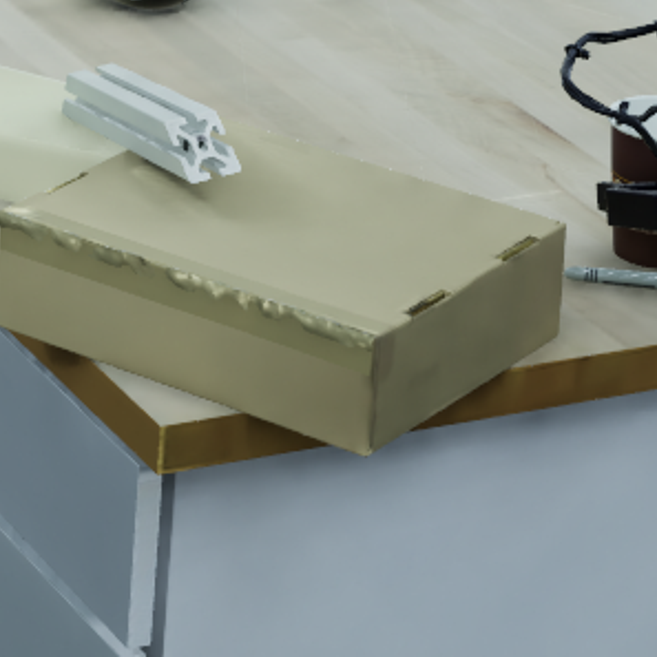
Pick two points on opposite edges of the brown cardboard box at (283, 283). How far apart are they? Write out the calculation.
Physical size ≈ 36.2 cm
Endpoints: (17, 202), (523, 357)
Apparent size = √((523 − 17)² + (357 − 202)²) = 529 px
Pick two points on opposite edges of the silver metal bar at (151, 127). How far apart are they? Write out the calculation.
Physical size ≈ 5.1 cm
Endpoints: (137, 154), (170, 91)
Apparent size = √((170 − 137)² + (154 − 91)²) = 71 px
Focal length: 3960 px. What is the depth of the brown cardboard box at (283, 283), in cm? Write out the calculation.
Depth = focal length × physical size / apparent size = 3960 × 36.2 / 529 = 271.0 cm
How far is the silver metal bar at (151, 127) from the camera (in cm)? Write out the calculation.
Depth = focal length × physical size / apparent size = 3960 × 5.1 / 71 = 284.5 cm
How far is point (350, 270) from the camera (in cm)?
264.7
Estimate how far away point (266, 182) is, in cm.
277.8
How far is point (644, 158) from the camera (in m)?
2.869
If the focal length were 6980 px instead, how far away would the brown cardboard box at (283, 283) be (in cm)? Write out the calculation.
Depth = focal length × physical size / apparent size = 6980 × 36.2 / 529 = 477.6 cm
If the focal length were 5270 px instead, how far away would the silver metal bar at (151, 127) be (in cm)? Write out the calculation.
Depth = focal length × physical size / apparent size = 5270 × 5.1 / 71 = 378.5 cm
